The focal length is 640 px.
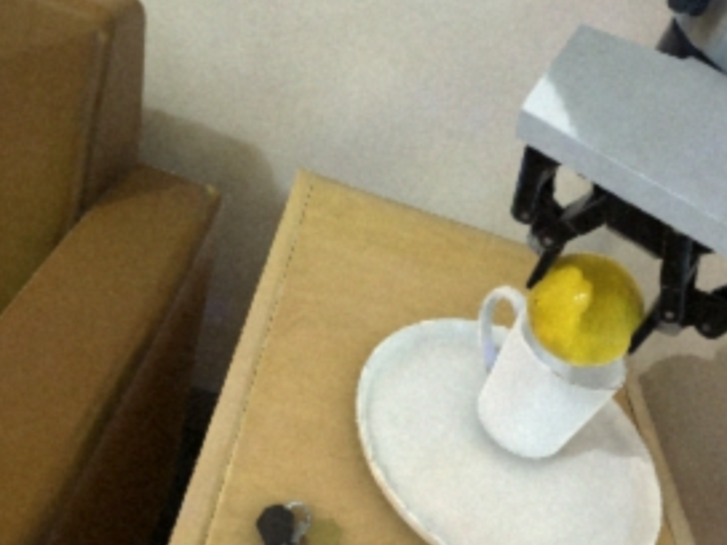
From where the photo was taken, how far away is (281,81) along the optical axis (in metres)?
0.91

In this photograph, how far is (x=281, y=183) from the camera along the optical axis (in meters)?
0.99

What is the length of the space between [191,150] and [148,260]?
1.266 ft

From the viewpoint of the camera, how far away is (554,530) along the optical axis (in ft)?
1.46

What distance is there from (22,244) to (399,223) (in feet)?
1.25

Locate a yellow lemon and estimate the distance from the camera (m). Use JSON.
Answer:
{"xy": [597, 327], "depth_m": 0.334}

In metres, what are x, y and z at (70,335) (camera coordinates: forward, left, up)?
(0.529, 0.229, -0.053)

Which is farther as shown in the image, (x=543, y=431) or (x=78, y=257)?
(x=78, y=257)

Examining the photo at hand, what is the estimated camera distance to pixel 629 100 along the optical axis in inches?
7.56

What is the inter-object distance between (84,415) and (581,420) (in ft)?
1.19

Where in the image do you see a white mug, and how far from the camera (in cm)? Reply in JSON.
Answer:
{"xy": [535, 418], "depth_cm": 45.4}

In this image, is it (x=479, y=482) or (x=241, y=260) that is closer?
(x=479, y=482)

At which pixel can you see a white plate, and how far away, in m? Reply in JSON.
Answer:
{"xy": [426, 471], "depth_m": 0.456}

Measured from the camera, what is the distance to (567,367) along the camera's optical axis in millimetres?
515

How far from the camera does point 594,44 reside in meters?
0.20

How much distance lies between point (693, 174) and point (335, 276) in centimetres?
46.0

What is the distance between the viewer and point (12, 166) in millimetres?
637

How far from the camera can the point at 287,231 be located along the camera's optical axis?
25.79 inches

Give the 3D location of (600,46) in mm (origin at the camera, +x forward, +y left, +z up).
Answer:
(199, -75, 69)

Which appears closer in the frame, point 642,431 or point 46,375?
point 46,375
